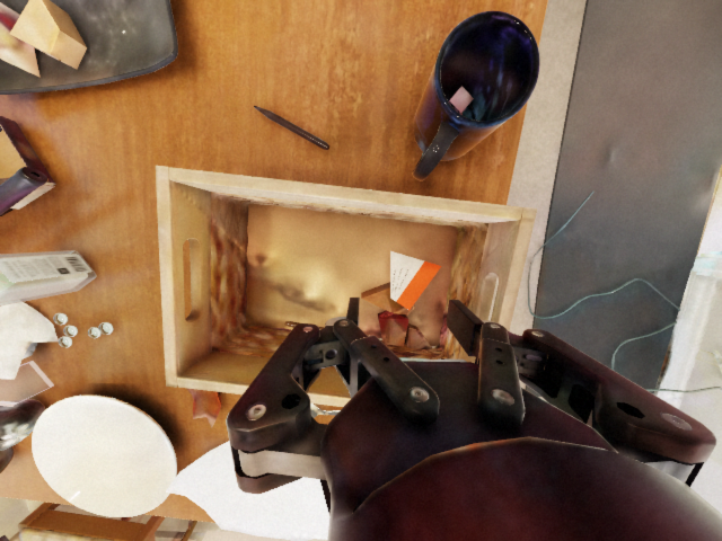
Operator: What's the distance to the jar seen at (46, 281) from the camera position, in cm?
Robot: 26.2 cm.
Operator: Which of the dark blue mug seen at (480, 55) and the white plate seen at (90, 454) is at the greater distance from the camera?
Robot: The white plate.
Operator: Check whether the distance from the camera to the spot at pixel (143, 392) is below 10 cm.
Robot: No.
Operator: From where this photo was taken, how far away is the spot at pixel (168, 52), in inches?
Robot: 9.3 in.
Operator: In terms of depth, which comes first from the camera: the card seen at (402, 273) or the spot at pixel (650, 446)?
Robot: The spot at pixel (650, 446).
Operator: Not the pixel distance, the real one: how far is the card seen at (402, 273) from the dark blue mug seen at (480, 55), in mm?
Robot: 224 mm.
